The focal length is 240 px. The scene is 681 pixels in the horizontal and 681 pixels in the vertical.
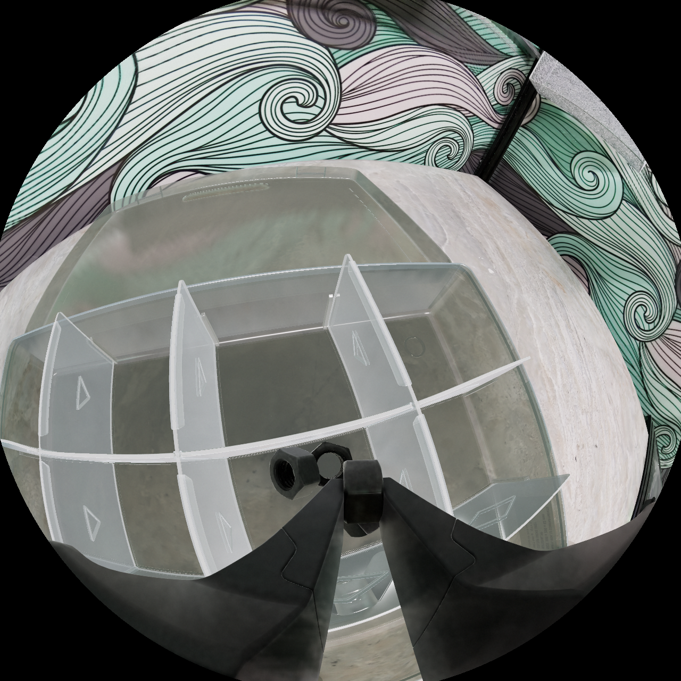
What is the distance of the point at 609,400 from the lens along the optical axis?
17.7 centimetres

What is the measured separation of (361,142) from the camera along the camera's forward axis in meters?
0.303

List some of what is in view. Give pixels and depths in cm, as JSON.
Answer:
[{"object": "black nut", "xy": [359, 472], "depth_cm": 6.5}, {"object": "black fastener", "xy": [285, 480], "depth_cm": 9.5}]

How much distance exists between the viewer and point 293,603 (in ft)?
0.058

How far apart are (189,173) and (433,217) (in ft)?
1.034

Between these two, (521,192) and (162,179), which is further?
(521,192)

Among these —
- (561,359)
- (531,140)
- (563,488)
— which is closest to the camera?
(563,488)

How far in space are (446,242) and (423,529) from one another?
0.249 metres

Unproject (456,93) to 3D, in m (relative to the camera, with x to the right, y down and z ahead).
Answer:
(0.209, -0.447, 0.241)

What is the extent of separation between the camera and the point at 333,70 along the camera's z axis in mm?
178

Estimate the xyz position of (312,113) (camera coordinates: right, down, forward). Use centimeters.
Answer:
(-3.9, -31.2, 23.1)

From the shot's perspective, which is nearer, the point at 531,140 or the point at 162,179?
the point at 162,179

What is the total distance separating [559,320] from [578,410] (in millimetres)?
114

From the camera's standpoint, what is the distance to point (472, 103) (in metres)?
0.263

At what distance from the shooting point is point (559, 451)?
13.4 cm

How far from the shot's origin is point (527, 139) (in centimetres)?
29.8

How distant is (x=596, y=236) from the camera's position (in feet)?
0.886

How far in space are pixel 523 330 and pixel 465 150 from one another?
0.468m
